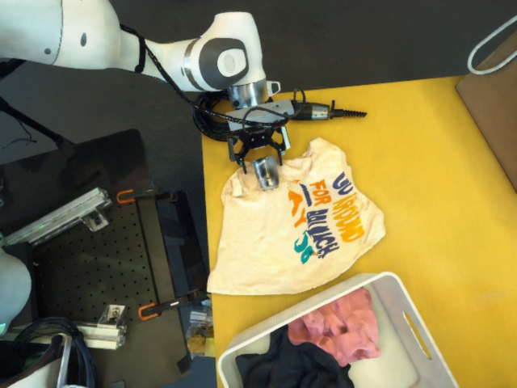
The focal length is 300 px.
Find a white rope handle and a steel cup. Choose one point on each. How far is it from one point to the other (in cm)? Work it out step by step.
White rope handle: pixel (505, 61), depth ≈ 65.1 cm
Steel cup: pixel (270, 171), depth ≈ 71.3 cm
Offset across the image ≈ 56.7 cm
Depth offset = 71.3 − 65.1 = 6.2 cm
Total distance = √(offset across the image² + depth offset²) = √(56.7² + 6.2²) = 57.0 cm
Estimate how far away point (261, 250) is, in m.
0.736
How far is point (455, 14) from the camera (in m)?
1.779
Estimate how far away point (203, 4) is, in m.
1.822
